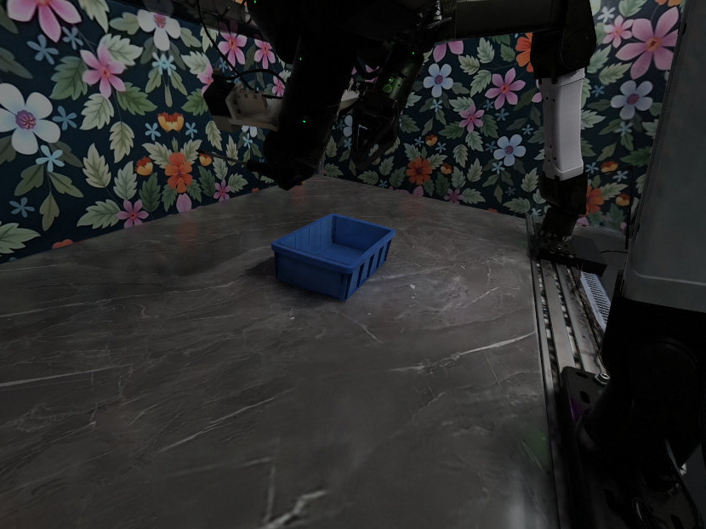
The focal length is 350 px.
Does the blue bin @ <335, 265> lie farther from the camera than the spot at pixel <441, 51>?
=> Nope.
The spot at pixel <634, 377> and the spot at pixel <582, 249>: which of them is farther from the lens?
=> The spot at pixel <582, 249>.
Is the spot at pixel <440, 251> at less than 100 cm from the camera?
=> Yep.
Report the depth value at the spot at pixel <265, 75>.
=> 95.1 cm.
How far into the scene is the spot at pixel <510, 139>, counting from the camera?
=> 104.9 cm.
